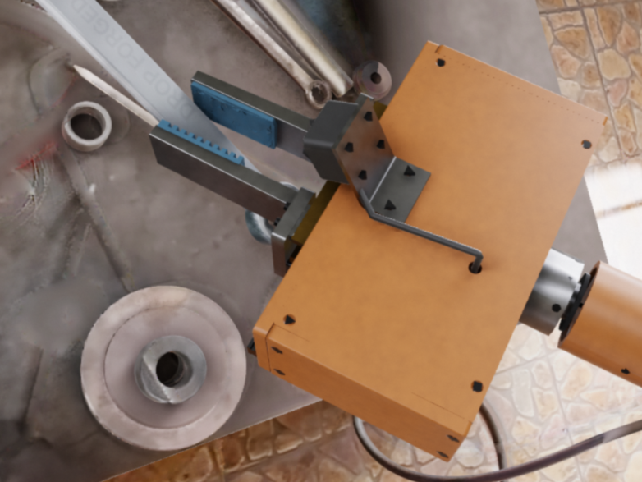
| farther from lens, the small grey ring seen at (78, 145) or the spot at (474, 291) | The small grey ring seen at (78, 145) |
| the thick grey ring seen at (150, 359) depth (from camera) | 53 centimeters |
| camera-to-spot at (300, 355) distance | 30 centimeters |
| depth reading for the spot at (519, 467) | 114 centimeters |
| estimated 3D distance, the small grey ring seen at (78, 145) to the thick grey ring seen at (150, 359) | 16 centimeters |
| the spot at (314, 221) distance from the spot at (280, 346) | 6 centimeters |
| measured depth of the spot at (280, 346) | 31 centimeters |
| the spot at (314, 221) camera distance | 33 centimeters |
